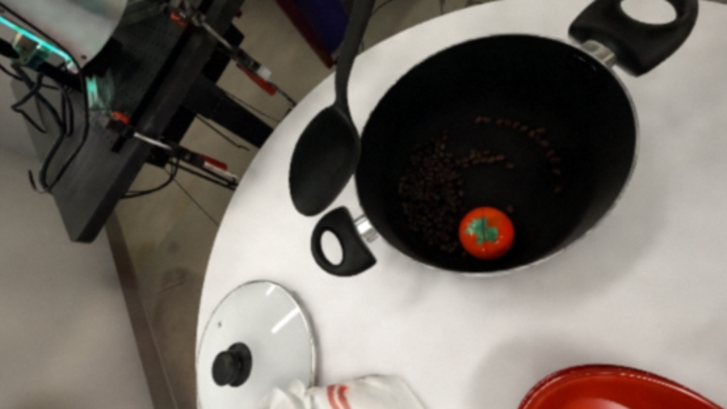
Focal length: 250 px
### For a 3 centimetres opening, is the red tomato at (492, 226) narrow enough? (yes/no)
no

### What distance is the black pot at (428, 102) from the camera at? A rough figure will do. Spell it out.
thirty-three centimetres

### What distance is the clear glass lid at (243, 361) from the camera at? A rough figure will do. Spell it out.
thirty-six centimetres

